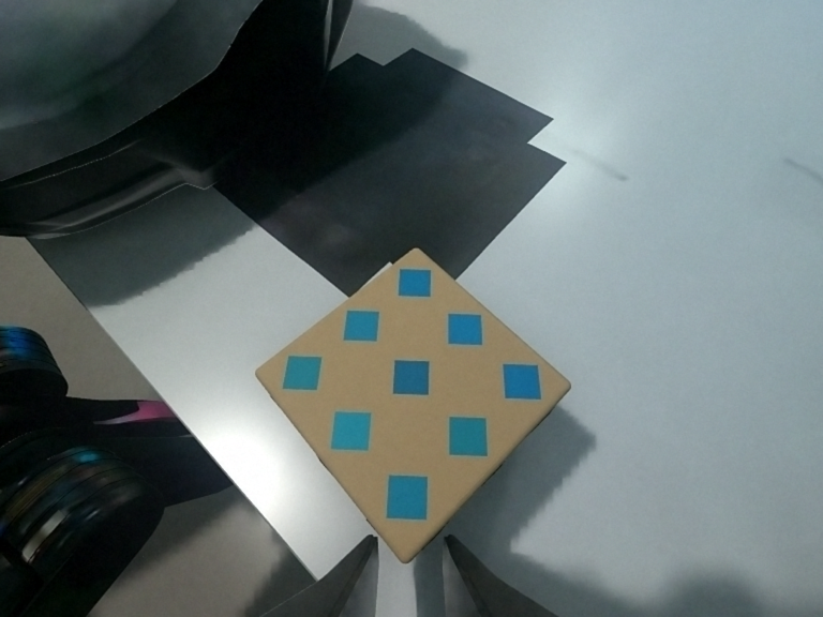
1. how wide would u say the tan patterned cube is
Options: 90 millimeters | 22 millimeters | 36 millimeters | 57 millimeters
57 millimeters
